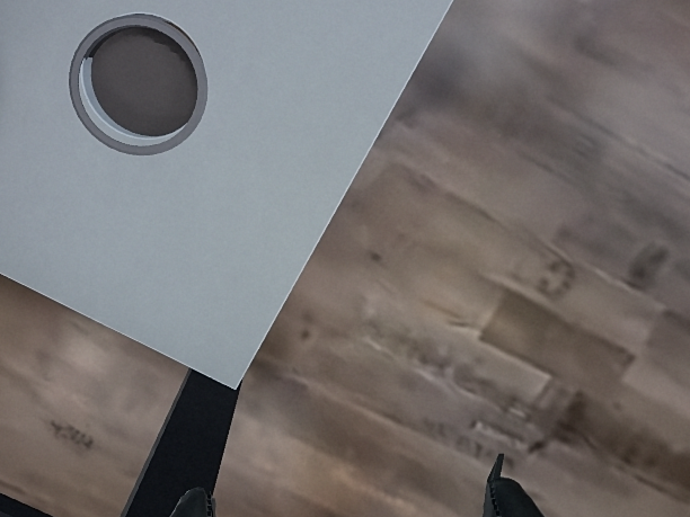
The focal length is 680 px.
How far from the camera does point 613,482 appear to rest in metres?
1.249

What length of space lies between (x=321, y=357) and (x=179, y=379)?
247 mm

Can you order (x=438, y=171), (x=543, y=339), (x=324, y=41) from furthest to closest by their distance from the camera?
1. (x=543, y=339)
2. (x=438, y=171)
3. (x=324, y=41)

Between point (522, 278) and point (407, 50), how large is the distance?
2.922 feet

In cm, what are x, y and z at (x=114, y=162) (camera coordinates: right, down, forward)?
(-10.9, -4.6, 31.9)

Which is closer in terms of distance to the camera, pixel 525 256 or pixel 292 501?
pixel 525 256

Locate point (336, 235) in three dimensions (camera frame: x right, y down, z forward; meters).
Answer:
(-0.014, -0.038, 1.120)

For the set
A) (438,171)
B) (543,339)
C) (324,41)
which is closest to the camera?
(324,41)

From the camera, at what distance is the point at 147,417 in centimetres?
118.1

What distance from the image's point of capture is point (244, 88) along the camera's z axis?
1.029 feet

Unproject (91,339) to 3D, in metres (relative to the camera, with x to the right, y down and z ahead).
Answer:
(-0.427, 0.137, 1.144)

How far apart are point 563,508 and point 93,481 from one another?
2.783 feet

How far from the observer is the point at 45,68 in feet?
1.010

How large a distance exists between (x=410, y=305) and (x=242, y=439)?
0.379 meters

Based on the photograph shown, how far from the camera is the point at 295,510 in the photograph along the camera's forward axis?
123.5 centimetres

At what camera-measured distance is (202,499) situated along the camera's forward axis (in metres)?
0.093

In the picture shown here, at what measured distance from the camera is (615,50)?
3.506ft

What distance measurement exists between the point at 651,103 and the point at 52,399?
3.657 feet

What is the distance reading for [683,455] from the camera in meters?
1.242

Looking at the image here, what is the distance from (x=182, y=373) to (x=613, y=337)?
0.748 m

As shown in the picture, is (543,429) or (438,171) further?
(543,429)

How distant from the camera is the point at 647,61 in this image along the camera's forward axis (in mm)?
1075

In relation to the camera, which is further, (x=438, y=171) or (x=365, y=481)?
(x=365, y=481)
